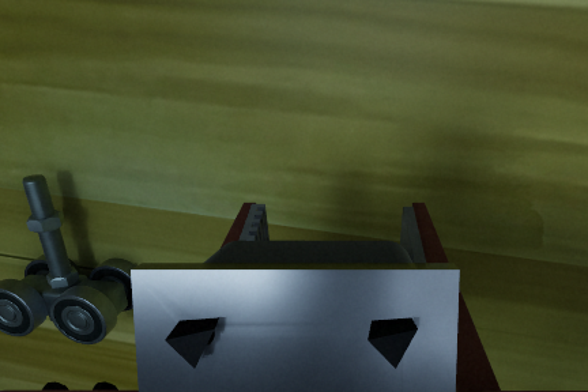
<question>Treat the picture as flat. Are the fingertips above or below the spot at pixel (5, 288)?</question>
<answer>Above.</answer>
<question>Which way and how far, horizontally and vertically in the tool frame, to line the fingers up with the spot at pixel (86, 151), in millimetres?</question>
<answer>Left by 148 millimeters, down by 28 millimeters.</answer>
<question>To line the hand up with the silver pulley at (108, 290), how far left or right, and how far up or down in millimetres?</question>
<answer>Left by 140 millimeters, down by 102 millimeters.</answer>
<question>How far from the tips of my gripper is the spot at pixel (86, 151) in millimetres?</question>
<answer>190 millimeters.</answer>
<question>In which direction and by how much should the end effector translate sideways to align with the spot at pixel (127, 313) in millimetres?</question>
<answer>Left by 147 millimeters.</answer>
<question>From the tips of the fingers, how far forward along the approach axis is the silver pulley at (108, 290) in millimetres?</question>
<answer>79 millimeters.</answer>
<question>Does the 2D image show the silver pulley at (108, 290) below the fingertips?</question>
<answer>Yes.</answer>
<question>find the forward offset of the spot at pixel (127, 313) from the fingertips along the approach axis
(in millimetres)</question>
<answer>98 millimeters.</answer>
